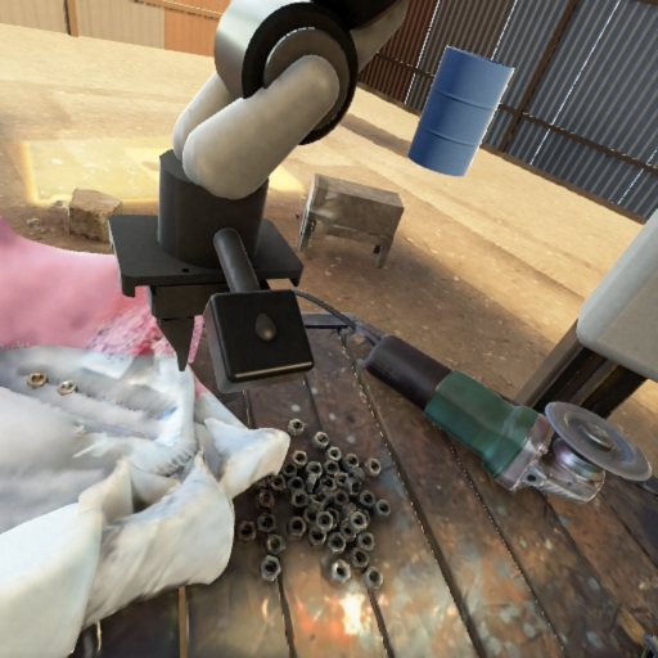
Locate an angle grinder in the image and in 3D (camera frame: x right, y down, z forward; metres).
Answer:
[571, 459], at (0.197, 0.106, 0.340)

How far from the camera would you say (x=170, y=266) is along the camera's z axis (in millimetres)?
221

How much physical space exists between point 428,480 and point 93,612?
10.24 inches

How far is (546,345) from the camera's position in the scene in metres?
1.86

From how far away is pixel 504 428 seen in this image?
363 mm

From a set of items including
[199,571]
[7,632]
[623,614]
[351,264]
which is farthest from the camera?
[351,264]

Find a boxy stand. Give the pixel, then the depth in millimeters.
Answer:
(342,208), 1839 millimeters

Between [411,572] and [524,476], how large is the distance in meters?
0.13

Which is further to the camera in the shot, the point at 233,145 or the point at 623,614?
the point at 623,614

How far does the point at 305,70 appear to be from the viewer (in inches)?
6.86

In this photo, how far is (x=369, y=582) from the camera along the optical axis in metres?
0.29

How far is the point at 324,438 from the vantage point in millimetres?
370

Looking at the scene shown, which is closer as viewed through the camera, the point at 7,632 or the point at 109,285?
the point at 7,632

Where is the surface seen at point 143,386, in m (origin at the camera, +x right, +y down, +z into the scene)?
(-0.149, 0.046, 0.336)

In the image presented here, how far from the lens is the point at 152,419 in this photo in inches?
12.62

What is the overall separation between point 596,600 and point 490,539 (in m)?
0.09

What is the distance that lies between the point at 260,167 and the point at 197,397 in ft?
0.71

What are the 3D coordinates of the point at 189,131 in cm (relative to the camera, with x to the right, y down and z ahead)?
(-6.9, -9.7, 20.7)

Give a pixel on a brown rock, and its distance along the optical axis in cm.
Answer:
(91,217), 158.9 cm

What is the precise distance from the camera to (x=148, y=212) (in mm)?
1925
